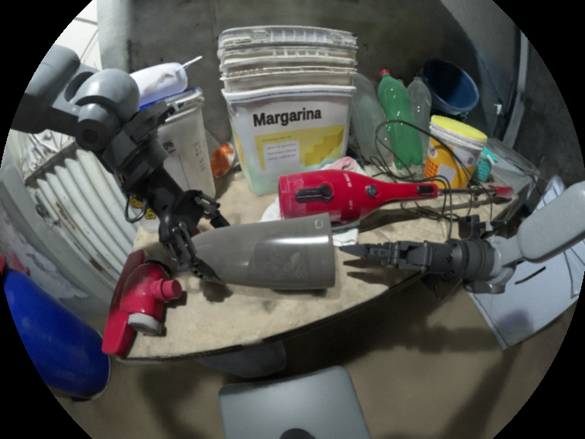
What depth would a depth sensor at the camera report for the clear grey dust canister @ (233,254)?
About 251 mm.
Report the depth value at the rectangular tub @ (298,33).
About 270 mm.
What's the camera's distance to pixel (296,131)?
About 407 mm.
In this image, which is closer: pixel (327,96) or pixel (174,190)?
Pixel (174,190).
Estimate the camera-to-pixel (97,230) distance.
About 742 mm.
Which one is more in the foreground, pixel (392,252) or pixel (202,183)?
Pixel (392,252).
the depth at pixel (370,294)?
About 287 mm.
